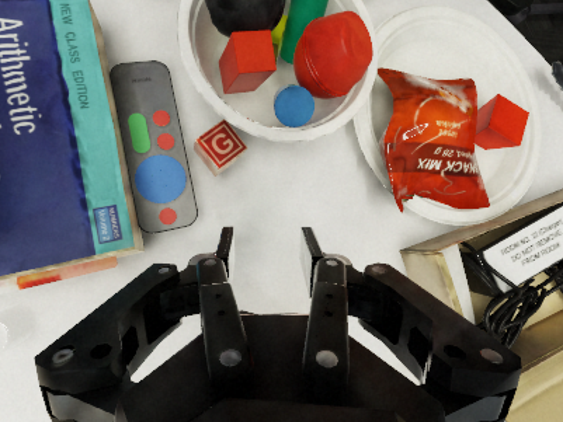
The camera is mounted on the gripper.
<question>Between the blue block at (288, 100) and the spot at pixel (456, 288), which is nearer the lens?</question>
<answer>blue block at (288, 100)</answer>
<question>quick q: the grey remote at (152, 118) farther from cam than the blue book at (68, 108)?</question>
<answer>yes</answer>
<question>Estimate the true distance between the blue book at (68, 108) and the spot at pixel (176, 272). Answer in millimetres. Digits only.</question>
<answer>154</answer>
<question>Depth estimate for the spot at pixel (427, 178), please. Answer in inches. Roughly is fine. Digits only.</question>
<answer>12</answer>
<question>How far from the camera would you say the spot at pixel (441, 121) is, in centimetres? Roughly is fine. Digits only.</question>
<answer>28</answer>
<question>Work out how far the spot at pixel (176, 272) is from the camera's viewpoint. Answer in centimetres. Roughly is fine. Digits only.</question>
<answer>13</answer>
